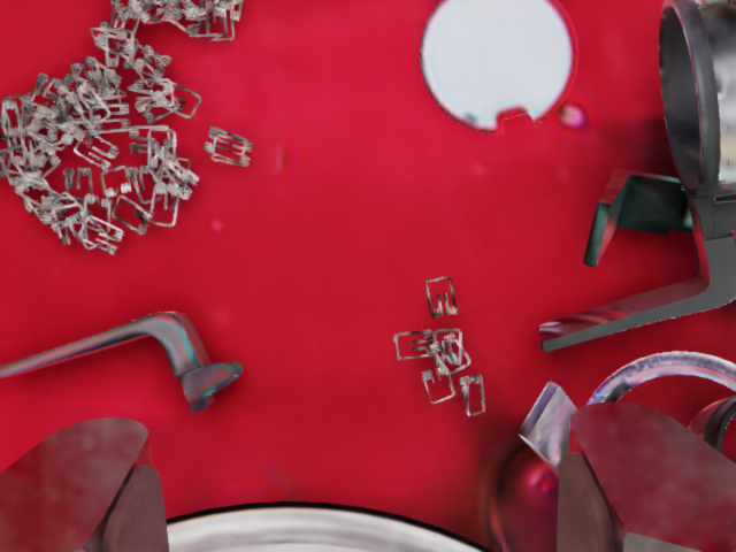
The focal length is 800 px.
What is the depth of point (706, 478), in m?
0.136
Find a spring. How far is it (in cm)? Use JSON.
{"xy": [430, 336], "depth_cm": 30.0}
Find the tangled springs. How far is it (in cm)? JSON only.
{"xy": [142, 102], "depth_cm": 29.9}
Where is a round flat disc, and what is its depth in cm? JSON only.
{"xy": [478, 62], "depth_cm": 30.7}
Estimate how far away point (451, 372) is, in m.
0.300
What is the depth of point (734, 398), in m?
0.283
